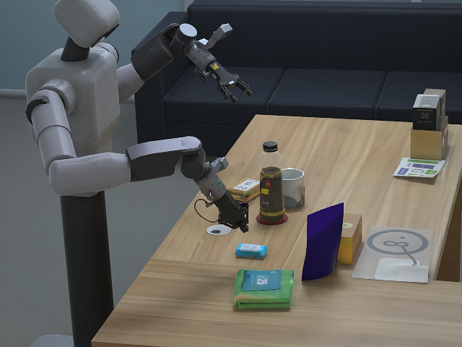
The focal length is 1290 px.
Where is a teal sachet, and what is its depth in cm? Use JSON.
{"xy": [264, 277], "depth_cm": 330.3}
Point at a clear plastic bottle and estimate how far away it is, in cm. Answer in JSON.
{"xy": [267, 204], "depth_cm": 367.2}
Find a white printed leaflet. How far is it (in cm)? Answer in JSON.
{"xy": [406, 163], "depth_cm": 407.7}
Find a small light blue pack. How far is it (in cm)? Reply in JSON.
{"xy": [259, 251], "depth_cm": 347.6}
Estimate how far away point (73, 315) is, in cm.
383.0
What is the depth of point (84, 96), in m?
3.47
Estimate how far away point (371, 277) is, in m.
3.35
